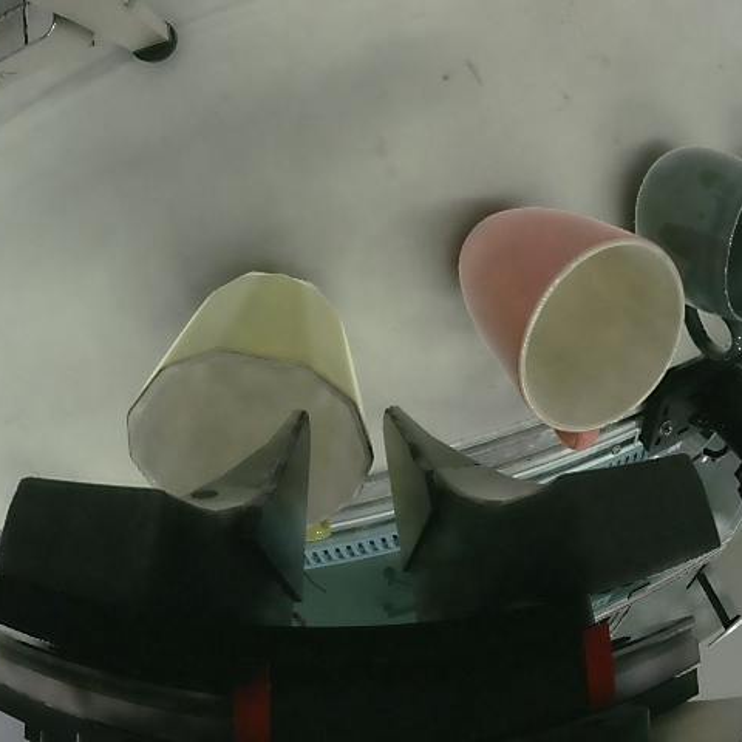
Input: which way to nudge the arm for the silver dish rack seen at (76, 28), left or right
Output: left
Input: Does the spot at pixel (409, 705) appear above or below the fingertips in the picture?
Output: below
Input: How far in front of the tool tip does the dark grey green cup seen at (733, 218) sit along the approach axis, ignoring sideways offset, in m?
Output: 0.042 m
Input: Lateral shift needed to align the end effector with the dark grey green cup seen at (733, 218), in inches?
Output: 7.2 in to the right
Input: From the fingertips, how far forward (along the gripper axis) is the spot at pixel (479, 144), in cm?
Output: 12.5 cm
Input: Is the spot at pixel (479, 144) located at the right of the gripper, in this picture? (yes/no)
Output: yes
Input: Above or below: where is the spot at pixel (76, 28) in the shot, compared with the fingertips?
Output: above
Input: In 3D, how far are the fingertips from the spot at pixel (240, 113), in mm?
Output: 150 mm
